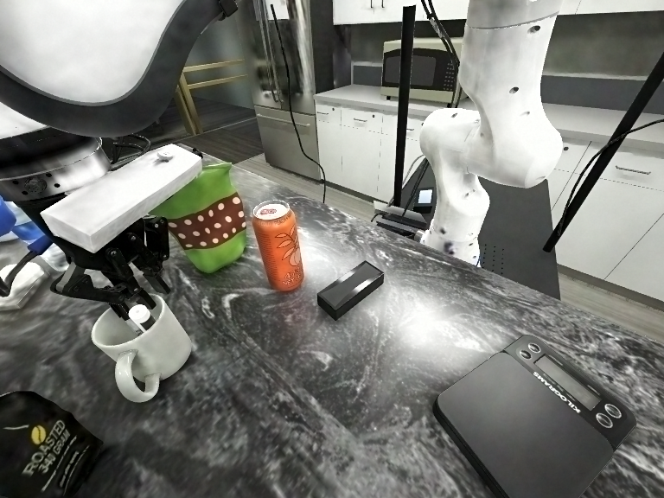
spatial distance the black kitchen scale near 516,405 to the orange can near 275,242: 36.2cm
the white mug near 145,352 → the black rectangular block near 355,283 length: 30.4cm
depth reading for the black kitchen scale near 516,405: 30.2cm
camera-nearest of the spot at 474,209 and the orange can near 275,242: The orange can near 275,242
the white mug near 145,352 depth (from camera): 32.8cm
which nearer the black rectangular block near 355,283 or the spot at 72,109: The spot at 72,109
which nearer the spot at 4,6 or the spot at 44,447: The spot at 4,6
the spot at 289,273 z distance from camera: 44.9cm
